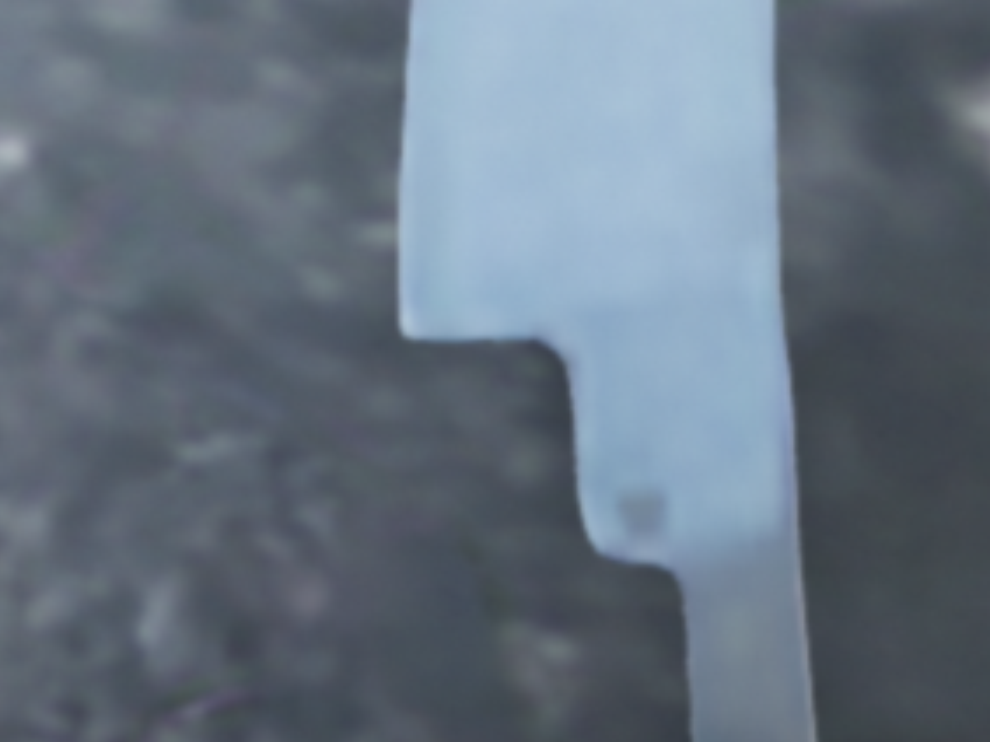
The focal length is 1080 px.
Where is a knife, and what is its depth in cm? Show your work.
Position in the image: (652, 246)
Opposite edges: (399, 311), (780, 294)
Apparent size = sqrt((780 - 399)^2 + (311 - 294)^2) = 381 px
Real size ≈ 3.2 cm
Distance from the camera = focal length * real size / apparent size = 1080 * 3.2 / 381 = 9.1 cm
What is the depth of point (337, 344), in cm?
14.4
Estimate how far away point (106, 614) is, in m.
0.141
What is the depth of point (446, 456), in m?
0.142
